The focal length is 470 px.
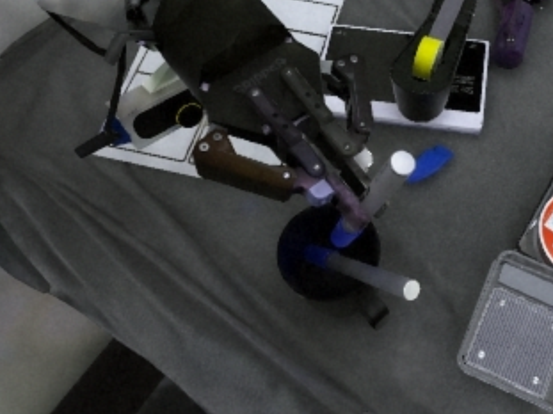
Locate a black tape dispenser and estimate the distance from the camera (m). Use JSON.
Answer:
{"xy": [416, 109], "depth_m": 0.467}

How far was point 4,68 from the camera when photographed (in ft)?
2.23

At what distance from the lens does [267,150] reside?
0.55 metres

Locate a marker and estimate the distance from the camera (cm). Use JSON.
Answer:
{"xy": [397, 164], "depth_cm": 22.0}

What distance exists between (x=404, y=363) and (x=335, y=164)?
224 millimetres

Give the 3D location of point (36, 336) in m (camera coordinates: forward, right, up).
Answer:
(1.004, -0.398, -0.235)

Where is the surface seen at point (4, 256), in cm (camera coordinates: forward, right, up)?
(58.1, -25.8, -5.1)

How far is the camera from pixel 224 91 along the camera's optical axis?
0.30 metres

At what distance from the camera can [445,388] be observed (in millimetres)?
408

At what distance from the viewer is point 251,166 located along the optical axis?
0.29m

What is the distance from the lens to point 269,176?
0.934 feet

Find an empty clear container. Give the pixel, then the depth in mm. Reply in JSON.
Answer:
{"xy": [537, 318], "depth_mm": 382}

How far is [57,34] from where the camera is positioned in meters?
0.69

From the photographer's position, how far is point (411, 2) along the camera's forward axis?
583 millimetres

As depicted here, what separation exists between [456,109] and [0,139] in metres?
0.51
